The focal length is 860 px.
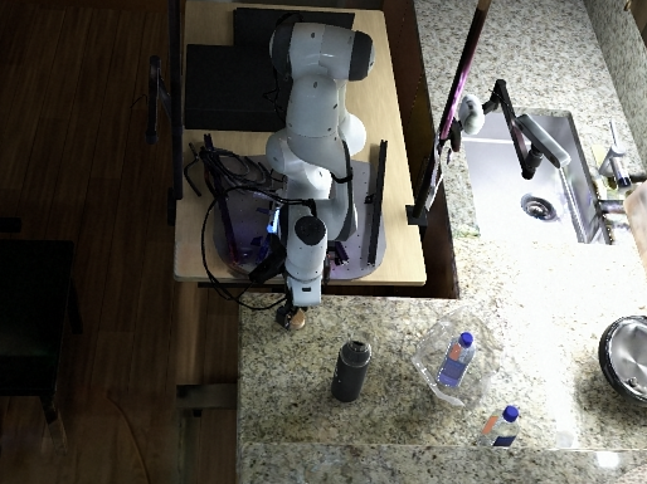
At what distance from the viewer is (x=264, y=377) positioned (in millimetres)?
2036

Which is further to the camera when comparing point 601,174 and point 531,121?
point 601,174

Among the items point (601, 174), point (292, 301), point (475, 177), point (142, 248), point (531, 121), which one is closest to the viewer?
point (292, 301)

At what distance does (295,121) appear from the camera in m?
1.77

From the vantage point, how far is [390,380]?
2.07 m

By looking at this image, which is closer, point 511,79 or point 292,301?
point 292,301

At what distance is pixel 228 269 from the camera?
2.29 m

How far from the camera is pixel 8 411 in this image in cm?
288.6

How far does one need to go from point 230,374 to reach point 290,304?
3.683 ft

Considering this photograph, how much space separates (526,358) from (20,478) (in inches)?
65.48

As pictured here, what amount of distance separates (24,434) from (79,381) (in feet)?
0.85

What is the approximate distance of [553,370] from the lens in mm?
2149

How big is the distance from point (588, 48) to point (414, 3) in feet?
2.04

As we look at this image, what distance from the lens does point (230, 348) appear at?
10.334 feet

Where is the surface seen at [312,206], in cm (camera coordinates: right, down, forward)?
(-2.4, -7.9, 194.3)

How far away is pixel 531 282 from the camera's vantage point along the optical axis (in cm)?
232.2

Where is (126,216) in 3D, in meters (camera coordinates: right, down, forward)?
(-0.799, -0.102, 3.488)

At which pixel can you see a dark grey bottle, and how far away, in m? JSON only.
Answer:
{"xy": [349, 365], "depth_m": 1.895}
